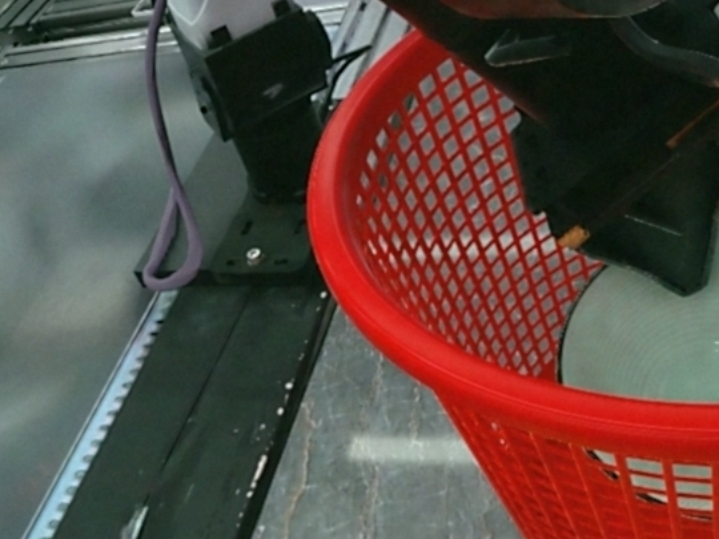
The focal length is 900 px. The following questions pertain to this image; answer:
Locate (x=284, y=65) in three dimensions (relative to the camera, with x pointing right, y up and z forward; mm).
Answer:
(-46, 124, 552)

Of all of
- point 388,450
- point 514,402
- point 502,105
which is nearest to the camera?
point 514,402

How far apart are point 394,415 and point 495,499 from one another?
8.1 centimetres

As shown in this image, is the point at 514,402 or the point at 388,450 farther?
the point at 388,450

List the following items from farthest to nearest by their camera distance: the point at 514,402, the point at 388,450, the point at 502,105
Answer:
the point at 502,105 > the point at 388,450 > the point at 514,402

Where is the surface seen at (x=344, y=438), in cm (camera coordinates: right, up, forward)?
(-0.8, -9.4, 50.5)

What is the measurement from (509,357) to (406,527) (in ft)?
0.337

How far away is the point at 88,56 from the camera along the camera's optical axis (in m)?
0.985

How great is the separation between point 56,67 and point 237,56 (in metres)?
0.515

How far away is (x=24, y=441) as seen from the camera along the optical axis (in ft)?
1.875

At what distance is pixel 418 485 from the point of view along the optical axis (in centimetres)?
46.9

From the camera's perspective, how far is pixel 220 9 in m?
0.518

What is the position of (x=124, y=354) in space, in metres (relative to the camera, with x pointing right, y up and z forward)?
(-0.156, -0.057, 0.605)

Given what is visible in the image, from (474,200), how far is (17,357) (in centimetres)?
33.5

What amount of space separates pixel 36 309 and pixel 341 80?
32.0 centimetres

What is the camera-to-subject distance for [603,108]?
279 mm

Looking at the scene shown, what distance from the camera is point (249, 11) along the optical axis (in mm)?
527

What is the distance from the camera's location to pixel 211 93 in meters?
0.555

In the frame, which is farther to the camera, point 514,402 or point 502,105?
point 502,105

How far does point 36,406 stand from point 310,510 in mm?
220

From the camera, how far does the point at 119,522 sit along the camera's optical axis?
504mm

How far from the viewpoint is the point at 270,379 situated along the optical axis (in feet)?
1.817
